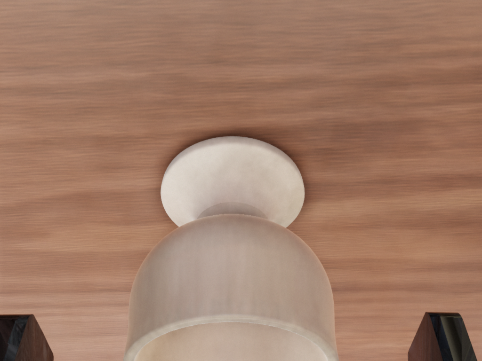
### Give the horizontal offset in the image from the fingertips to the surface at (412, 277). I need it in cm. No need to be exact. Say it as you would aloud.
six centimetres right

### Approach-axis distance from fingertips to the surface at (412, 277), please. I need it in cm. No need to be exact. Say it as you would aloud.
four centimetres

### what's the forward distance to the surface at (122, 72) from the fingertips along the approach axis
I need it in cm. No need to be exact. Say it as you would aloud.
three centimetres

### left/right distance from the fingertips to the surface at (36, 292)
I need it in cm. No need to be exact. Say it as you would aloud.
seven centimetres left

